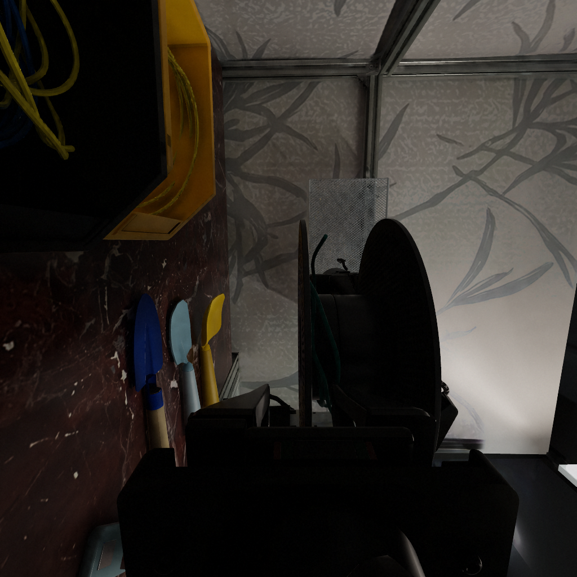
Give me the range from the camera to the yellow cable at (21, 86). around 4.2 inches
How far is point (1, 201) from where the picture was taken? around 6.3 inches
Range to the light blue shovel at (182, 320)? around 17.2 inches
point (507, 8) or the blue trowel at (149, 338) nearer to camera the blue trowel at (149, 338)
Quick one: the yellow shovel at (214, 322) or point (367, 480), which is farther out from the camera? the yellow shovel at (214, 322)
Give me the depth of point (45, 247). around 6.0 inches
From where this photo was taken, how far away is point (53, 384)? around 8.0 inches
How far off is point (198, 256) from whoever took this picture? around 20.6 inches
